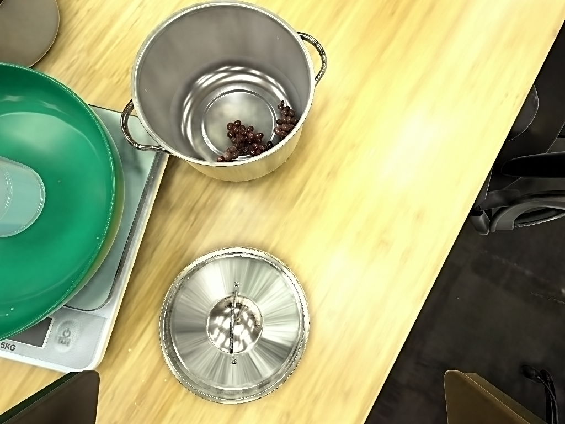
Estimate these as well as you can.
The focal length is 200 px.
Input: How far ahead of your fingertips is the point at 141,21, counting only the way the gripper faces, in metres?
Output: 0.106m.
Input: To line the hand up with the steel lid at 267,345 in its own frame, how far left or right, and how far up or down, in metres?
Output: Left by 0.009m, down by 0.043m.
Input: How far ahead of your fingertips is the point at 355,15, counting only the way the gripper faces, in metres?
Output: 0.111m.
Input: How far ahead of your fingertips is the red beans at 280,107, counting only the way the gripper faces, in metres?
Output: 0.100m.
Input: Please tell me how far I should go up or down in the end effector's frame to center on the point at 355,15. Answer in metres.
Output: Up by 0.264m.
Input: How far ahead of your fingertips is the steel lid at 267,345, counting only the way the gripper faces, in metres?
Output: 0.109m.
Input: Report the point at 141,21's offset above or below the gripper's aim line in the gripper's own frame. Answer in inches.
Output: Up by 9.9in.
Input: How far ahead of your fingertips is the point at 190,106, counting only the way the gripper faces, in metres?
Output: 0.106m.
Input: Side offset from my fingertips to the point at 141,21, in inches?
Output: Left by 5.3in.
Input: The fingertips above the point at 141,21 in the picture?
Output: No.
